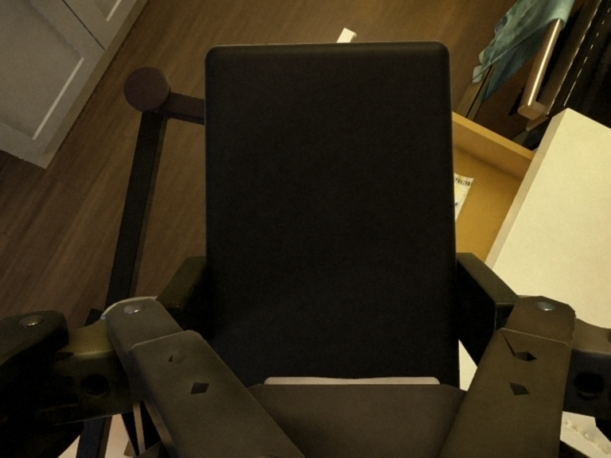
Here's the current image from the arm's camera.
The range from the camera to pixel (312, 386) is 7.1 cm.
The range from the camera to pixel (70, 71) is 136.6 cm.
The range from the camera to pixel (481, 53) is 102.9 cm.
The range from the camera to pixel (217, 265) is 12.8 cm.
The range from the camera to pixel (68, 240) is 150.0 cm.
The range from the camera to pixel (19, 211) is 150.7 cm.
